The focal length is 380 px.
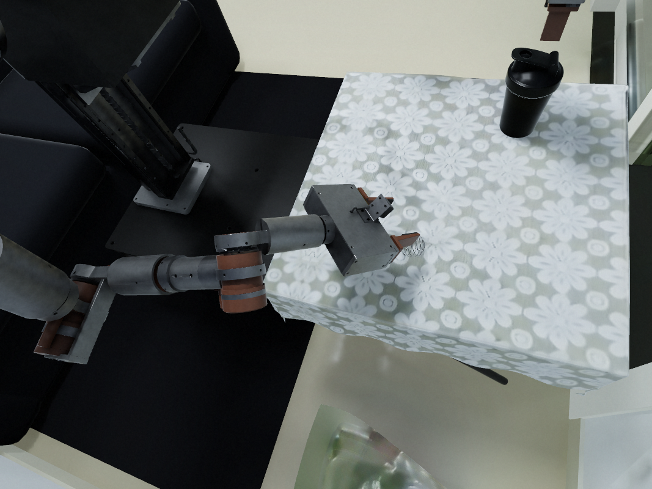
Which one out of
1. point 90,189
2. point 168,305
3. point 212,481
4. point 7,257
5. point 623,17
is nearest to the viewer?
point 7,257

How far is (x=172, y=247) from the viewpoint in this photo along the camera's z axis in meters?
1.026

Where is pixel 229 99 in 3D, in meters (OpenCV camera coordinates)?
(-0.465, -0.697, 1.832)

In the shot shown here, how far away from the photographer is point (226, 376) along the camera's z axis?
121.7 cm

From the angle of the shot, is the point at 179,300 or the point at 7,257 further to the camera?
the point at 179,300

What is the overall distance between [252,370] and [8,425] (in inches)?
28.57

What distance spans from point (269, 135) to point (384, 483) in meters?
0.953

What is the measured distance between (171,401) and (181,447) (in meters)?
0.143

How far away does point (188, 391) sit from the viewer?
1.219 m

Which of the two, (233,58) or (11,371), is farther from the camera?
(233,58)

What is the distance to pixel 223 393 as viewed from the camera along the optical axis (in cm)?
119.5

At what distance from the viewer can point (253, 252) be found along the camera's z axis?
0.473m

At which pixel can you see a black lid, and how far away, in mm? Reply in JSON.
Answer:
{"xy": [532, 82], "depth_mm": 648}

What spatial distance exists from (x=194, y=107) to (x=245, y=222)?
896 mm

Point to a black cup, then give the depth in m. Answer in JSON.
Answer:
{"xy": [521, 109], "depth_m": 0.699}

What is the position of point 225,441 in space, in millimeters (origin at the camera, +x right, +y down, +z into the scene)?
(-299, 583, 1129)

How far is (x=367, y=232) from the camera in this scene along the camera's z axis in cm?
55.8

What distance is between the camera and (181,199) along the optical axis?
107.7 cm

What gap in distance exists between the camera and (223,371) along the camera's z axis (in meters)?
1.227
